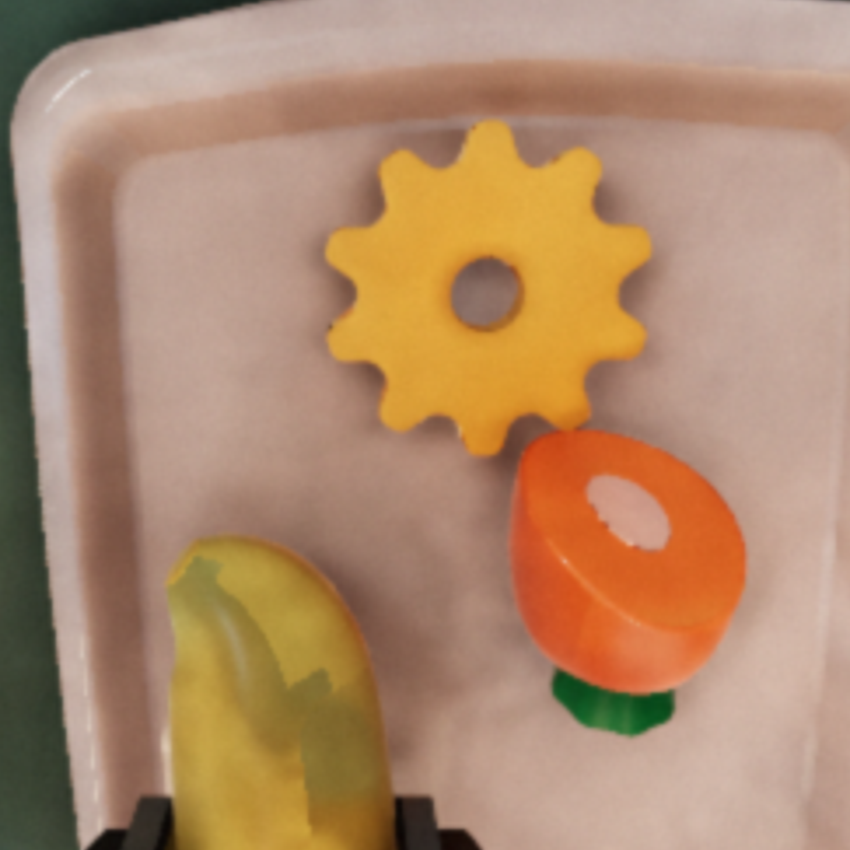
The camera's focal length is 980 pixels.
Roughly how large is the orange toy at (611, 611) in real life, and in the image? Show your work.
Physical size ≈ 4.9 cm
Opposite edges: (586, 727), (649, 444)
Size in pixels = √((649 - 586)² + (727 - 444)²) = 290 px
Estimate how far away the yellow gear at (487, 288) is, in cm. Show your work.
Physical size ≈ 5.4 cm
Opposite edges: (487, 119), (487, 454)
Size in pixels = 454 - 119 = 335 px
Depth = focal length · physical size / size in pixels = 980 · 5.4 / 335 = 15.8 cm
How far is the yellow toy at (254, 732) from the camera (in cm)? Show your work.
Physical size ≈ 3.2 cm
Opposite edges: (168, 735), (384, 730)
Size in pixels = √((384 - 168)² + (735 - 730)²) = 216 px
Depth = focal length · physical size / size in pixels = 980 · 3.2 / 216 = 14.5 cm
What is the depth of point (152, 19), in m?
0.16
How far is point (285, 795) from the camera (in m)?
0.14
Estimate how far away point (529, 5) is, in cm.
14.7
